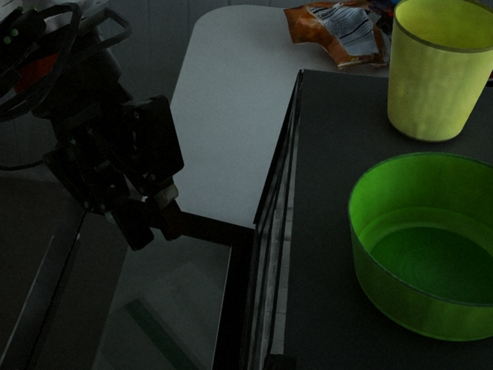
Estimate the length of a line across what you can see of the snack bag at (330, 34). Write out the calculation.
Physical size ≈ 11.8 cm
Edge pixels: (291, 38), (382, 31)
Size in the image = √((382 - 291)² + (38 - 31)²) = 91 px
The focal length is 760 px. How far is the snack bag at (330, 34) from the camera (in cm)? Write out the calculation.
Distance = focal length · physical size / size in the image = 760 · 11.8 / 91 = 98.5 cm
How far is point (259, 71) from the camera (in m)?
0.977
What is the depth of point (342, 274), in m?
0.448
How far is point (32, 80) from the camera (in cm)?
53.8
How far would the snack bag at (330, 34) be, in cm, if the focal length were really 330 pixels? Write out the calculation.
Distance = focal length · physical size / size in the image = 330 · 11.8 / 91 = 42.8 cm
